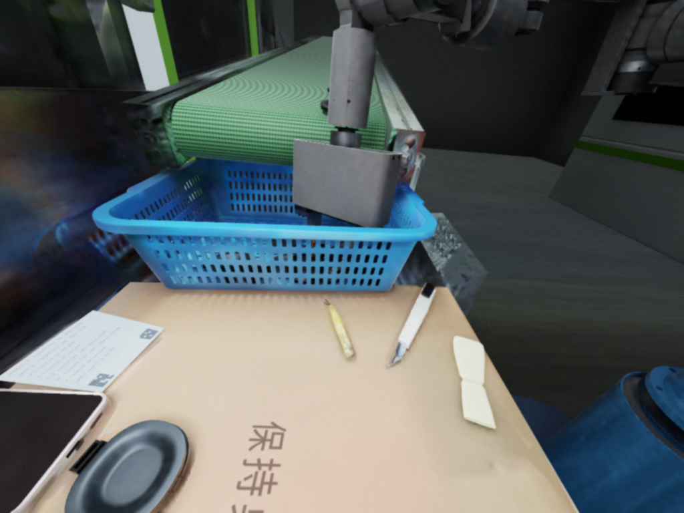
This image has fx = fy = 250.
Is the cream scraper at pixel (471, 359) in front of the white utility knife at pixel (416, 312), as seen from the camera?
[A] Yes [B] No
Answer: A
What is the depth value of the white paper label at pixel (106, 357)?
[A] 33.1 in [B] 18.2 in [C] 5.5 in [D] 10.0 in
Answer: D
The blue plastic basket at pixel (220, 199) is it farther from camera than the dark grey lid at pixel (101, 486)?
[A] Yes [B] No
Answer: A
